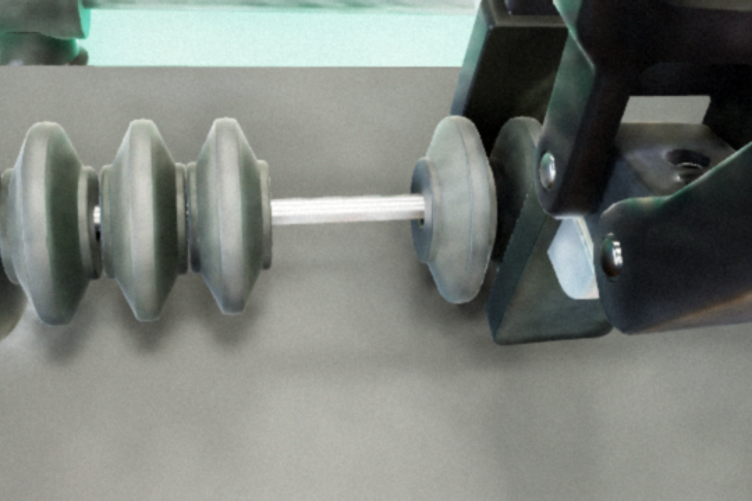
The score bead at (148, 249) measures 1.2 cm across.
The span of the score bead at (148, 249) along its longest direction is 3.0 cm.
